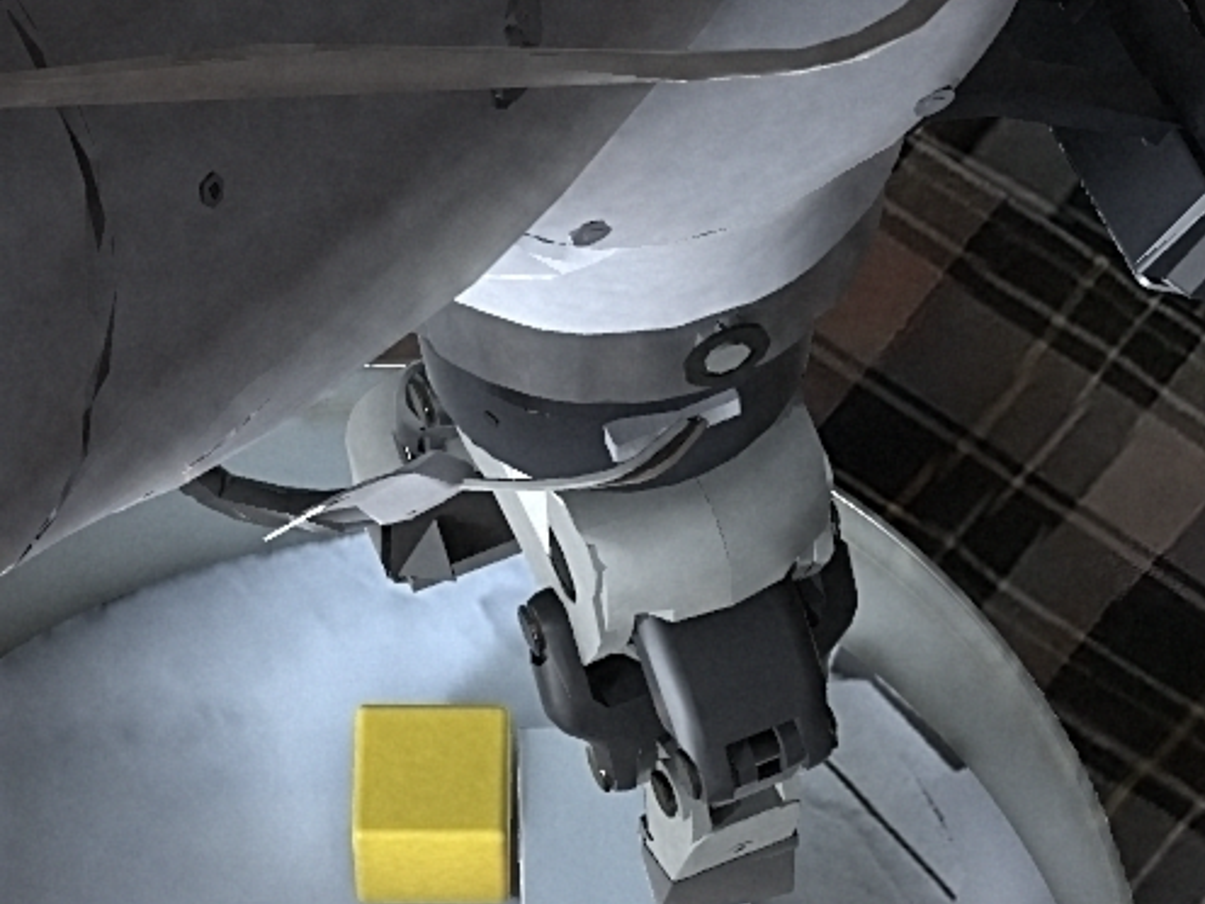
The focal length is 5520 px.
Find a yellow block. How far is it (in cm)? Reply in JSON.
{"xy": [411, 769], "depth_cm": 97.3}
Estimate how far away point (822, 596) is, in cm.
82.1
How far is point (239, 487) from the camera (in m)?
0.757
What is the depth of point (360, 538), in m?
1.021
